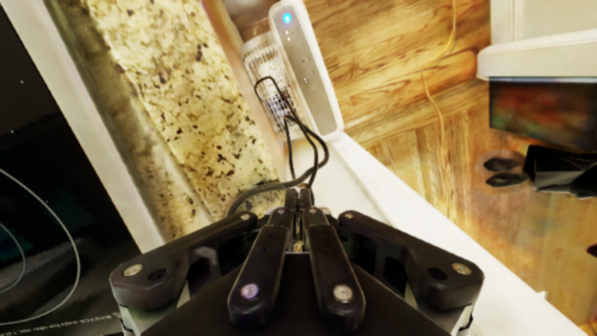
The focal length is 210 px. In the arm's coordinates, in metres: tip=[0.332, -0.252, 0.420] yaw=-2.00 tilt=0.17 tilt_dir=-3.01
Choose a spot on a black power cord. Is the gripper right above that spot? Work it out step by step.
Black power cord: at (290, 107)
Spot straight below the gripper: (284, 118)
Offset right in the picture: about 0.013 m
Offset up in the picture: about 0.026 m
Picture right, in the arm's axes = (cos(yaw), sin(yaw)) = (cos(-2.00), sin(-2.00)) = (-0.416, -0.909)
Picture up, in the arm's axes = (-sin(yaw), cos(yaw)) = (0.909, -0.416)
Move = offset right * picture right + offset up * picture up = 0.013 * (-0.416, -0.909) + 0.026 * (0.909, -0.416) = (0.018, -0.023) m
New position = tip + move = (0.332, -0.252) + (0.018, -0.023) = (0.350, -0.275) m
Distance to move = sqrt(0.018^2 + (-0.023)^2) = 0.029 m
Lined up (within 0.02 m)? 0.029 >= 0.02, so no
